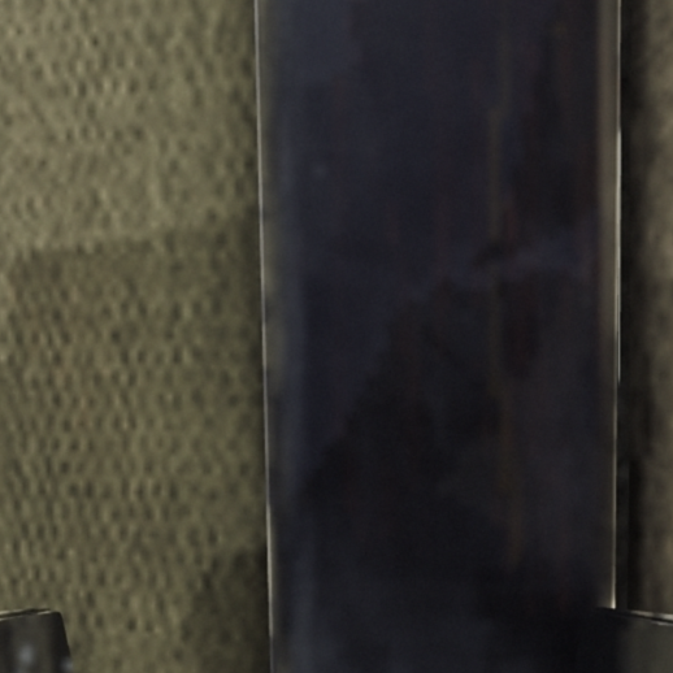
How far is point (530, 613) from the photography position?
0.118 m

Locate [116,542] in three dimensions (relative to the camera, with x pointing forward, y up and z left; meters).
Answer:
(0.140, -0.033, 0.035)

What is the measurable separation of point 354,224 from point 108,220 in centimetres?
4.5

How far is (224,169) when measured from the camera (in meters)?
0.134

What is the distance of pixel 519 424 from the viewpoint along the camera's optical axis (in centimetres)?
11.7

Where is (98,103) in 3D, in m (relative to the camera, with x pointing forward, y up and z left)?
(0.140, 0.036, 0.037)

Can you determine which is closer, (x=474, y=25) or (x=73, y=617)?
(x=474, y=25)

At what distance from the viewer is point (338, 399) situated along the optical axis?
11.6cm

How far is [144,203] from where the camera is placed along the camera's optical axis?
5.43 inches

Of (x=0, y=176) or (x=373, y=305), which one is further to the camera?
(x=0, y=176)

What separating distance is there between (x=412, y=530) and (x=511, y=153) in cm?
5.1

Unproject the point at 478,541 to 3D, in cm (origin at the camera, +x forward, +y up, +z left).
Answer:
(11.7, -2.7, -1.9)

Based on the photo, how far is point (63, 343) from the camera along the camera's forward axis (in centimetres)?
14.2

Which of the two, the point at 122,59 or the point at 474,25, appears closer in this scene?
the point at 474,25

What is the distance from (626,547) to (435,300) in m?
0.044

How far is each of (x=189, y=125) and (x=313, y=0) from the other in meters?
0.031

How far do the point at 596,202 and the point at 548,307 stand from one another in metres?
0.015

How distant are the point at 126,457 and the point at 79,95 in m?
0.057

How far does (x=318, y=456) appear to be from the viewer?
0.116m

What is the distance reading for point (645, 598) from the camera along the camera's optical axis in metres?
0.121

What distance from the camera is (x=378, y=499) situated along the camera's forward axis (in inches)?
4.58
